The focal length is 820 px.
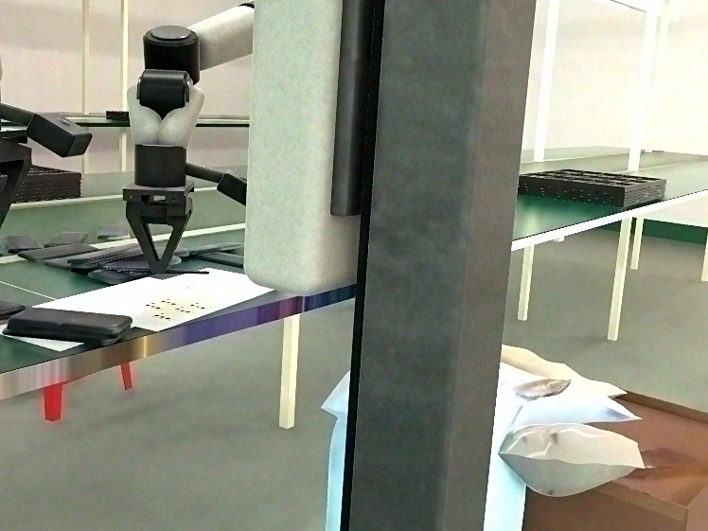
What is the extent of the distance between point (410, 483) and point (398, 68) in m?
0.372

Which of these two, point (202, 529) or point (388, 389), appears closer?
point (388, 389)

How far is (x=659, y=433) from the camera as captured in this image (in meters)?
1.426

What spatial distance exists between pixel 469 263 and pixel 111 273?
1.915ft

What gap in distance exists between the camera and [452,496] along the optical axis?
2.489ft

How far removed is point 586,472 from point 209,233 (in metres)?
0.764

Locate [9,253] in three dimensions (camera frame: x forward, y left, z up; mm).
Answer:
(1248, 529, 19)

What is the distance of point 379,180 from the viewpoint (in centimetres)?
73.3

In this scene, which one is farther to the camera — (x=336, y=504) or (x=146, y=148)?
(x=336, y=504)

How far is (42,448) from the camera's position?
2.319 m

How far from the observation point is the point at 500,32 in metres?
0.681

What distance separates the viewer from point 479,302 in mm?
736

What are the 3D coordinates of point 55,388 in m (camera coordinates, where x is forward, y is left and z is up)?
(2.499, 0.913, -0.376)

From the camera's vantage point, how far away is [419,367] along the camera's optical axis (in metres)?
0.736

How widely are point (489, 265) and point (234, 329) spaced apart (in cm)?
37.9

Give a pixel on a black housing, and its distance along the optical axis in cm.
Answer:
(44, 320), 84.0 cm

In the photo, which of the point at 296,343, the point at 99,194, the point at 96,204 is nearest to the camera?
the point at 96,204

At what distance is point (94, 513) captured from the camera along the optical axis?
199.7 cm

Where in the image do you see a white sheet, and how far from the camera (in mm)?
[221, 283], 1118 mm
